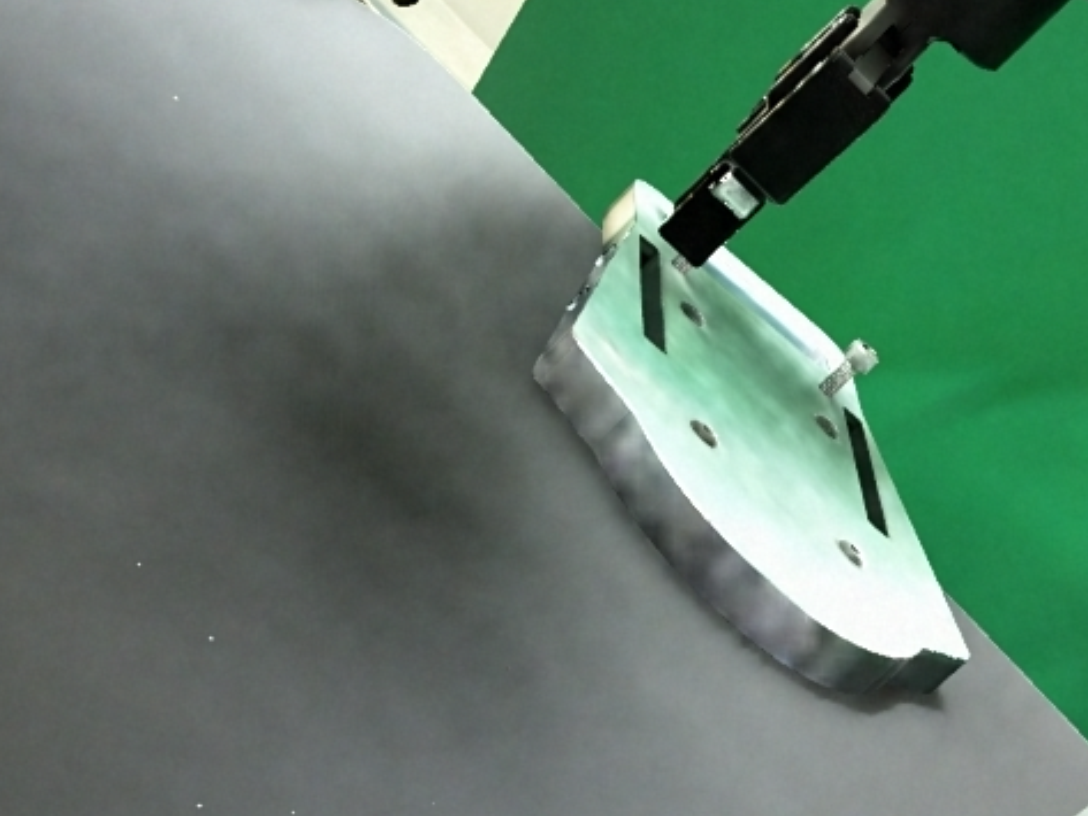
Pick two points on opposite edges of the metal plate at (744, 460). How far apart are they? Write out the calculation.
Actual size: about 19.0 cm
Opposite edges: (593, 268), (946, 680)
Size in pixels = sqrt((946 - 593)^2 + (680 - 268)^2) = 543 px
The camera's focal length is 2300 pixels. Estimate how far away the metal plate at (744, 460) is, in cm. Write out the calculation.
Depth = focal length * actual size / size in pixels = 2300 * 19.0 / 543 = 80.5 cm
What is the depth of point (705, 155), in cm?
126.8
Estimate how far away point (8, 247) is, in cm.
56.3
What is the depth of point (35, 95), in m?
0.637
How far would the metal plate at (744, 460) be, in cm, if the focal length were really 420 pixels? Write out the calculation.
Depth = focal length * actual size / size in pixels = 420 * 19.0 / 543 = 14.7 cm
